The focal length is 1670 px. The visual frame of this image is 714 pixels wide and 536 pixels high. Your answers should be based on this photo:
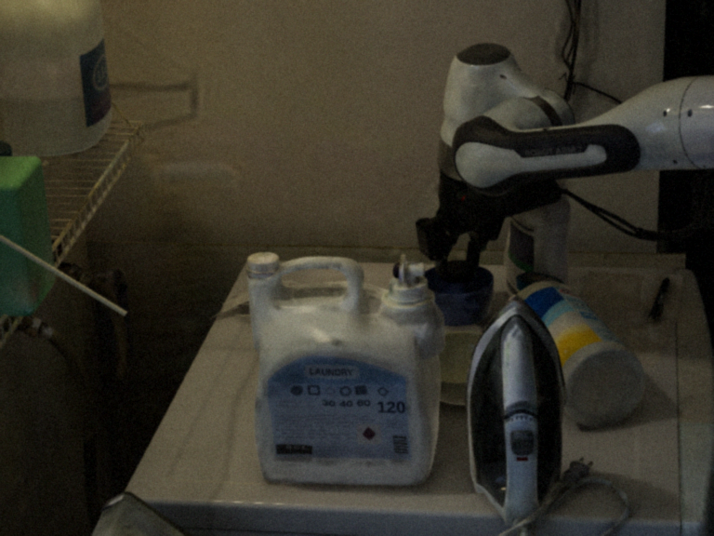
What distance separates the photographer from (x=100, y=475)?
2812mm

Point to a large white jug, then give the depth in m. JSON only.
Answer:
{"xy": [366, 377], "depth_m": 1.887}

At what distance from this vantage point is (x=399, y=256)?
2.639 m

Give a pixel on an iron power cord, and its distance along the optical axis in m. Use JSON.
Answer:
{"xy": [602, 481], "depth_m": 1.927}

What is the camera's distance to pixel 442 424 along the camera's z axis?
2084 millimetres

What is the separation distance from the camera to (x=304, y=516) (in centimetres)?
193.2

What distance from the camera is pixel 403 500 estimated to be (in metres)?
1.927

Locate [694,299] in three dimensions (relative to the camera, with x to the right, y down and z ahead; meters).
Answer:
(0.478, 0.044, 2.364)

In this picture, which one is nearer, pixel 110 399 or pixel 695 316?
pixel 695 316

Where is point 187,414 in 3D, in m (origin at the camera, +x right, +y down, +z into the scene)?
(-0.217, 0.187, 2.136)

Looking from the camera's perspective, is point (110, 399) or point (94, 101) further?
point (110, 399)

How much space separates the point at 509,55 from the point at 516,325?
473 mm

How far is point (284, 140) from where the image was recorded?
8.509ft

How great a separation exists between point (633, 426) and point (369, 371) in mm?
377

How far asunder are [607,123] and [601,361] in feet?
0.950

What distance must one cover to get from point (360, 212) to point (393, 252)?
8.3 cm

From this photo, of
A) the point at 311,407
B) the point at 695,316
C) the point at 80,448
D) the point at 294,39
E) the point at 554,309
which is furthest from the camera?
the point at 80,448

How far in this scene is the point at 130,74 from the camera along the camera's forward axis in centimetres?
258.7

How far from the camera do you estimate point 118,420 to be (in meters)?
2.491
